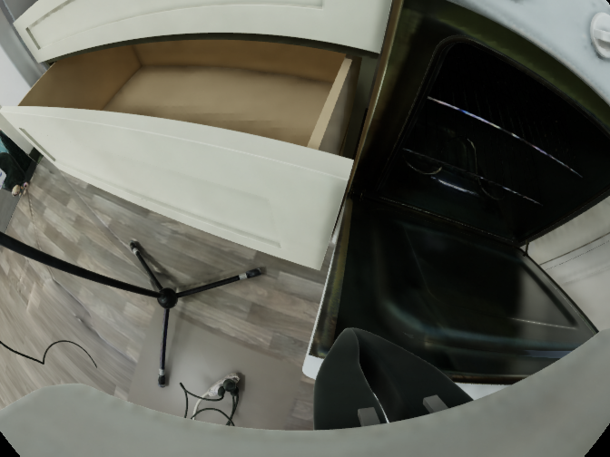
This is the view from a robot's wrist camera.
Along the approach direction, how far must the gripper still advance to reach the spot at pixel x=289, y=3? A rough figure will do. 4 cm
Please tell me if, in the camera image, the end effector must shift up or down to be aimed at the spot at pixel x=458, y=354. Down
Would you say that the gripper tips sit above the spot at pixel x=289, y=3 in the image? No
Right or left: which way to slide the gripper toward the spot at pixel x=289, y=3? Left
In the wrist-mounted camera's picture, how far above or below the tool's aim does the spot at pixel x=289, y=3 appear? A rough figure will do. 30 cm up
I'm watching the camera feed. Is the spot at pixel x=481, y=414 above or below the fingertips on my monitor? Below
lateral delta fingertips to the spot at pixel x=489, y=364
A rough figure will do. 13 cm right
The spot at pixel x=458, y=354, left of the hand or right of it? Right
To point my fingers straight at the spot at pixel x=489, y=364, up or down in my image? Down
